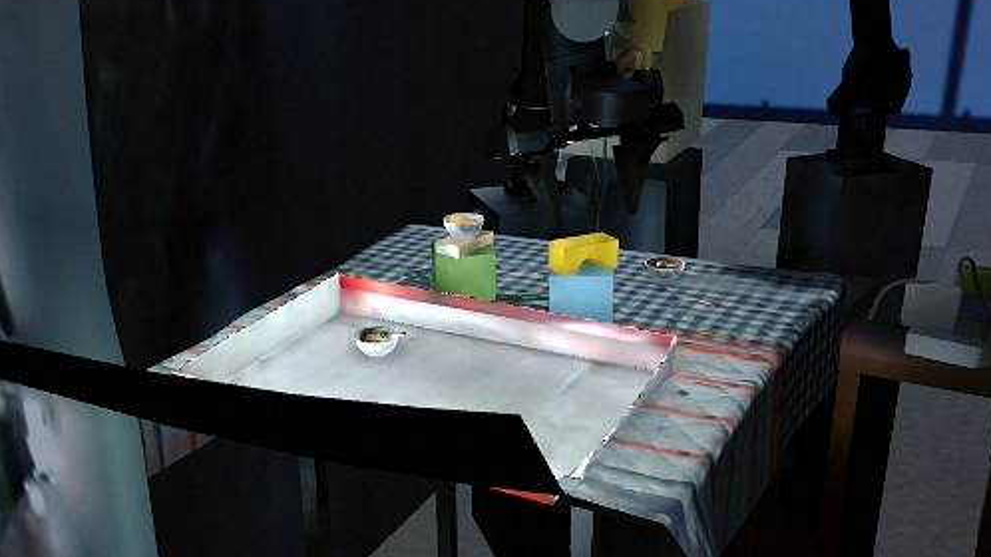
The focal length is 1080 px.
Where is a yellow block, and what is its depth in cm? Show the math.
Pixel: (597, 247)
Edges: (549, 259), (618, 247)
Size in pixels = √((618 − 549)² + (259 − 247)²) = 70 px
True size ≈ 6.6 cm
Distance from the camera = focal length × true size / size in pixels = 1080 × 6.6 / 70 = 101.8 cm
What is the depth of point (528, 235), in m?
1.46
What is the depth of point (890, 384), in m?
1.66
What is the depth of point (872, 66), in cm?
148.9
